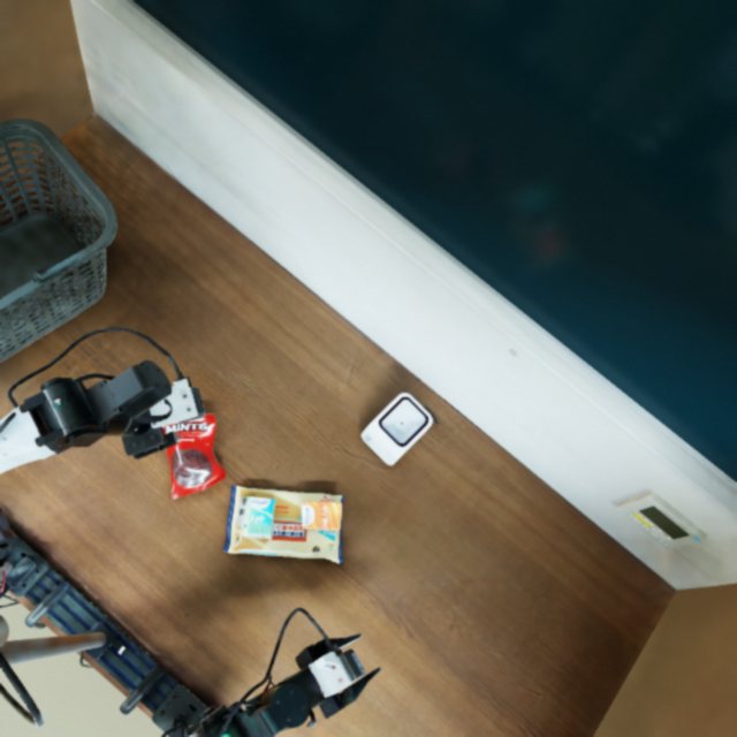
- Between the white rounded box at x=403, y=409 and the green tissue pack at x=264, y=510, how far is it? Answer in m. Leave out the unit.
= 0.34
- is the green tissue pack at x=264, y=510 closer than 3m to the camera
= Yes
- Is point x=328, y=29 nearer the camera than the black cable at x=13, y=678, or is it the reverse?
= black cable at x=13, y=678
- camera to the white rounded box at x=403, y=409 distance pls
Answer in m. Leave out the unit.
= 1.51
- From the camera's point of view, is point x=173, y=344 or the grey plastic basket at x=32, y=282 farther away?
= point x=173, y=344
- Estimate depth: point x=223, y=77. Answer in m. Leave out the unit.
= 1.31
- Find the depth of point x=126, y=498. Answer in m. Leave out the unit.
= 1.41
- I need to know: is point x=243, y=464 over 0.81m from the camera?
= Yes
